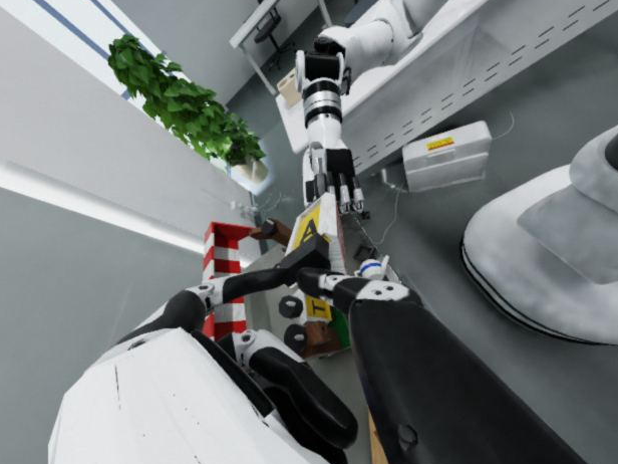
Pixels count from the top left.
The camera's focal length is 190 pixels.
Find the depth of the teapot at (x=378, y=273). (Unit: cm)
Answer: 31.9 cm
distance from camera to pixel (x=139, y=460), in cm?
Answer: 2.4 cm
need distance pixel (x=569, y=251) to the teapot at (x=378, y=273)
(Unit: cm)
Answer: 49.6 cm
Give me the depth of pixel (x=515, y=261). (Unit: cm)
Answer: 60.7 cm
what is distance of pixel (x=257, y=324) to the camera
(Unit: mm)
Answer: 445 mm
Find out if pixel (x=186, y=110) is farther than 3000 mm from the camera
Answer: No
